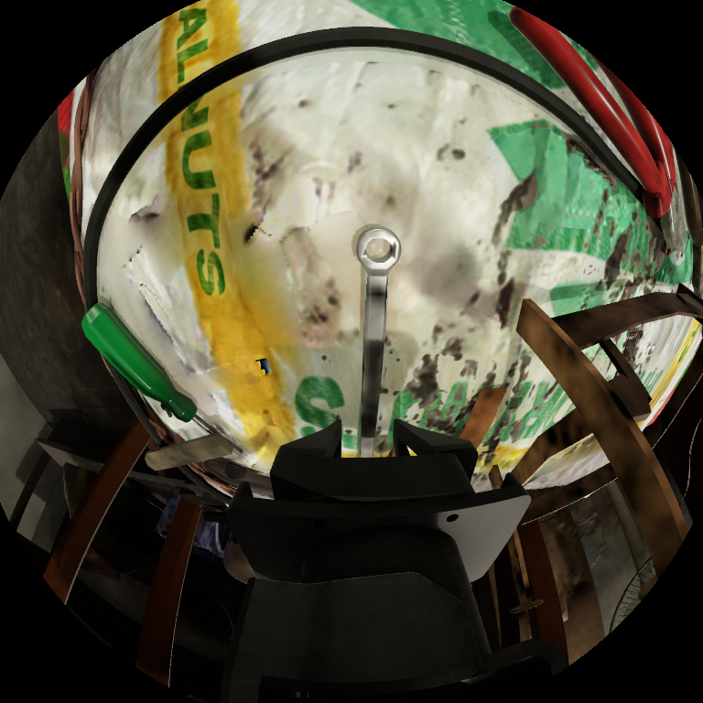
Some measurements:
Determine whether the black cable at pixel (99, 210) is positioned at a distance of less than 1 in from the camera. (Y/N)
N
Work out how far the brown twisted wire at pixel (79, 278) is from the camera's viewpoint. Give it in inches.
The camera is 3.8 in from the brown twisted wire at pixel (79, 278).
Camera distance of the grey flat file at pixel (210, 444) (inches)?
It's roughly 6.2 in from the lens.
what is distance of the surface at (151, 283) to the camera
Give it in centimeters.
Estimated at 11.0 cm.
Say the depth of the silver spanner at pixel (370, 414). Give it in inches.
The camera is 6.1 in from the silver spanner at pixel (370, 414).
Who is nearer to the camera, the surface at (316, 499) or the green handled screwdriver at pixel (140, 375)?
It looks like the surface at (316, 499) is nearer.
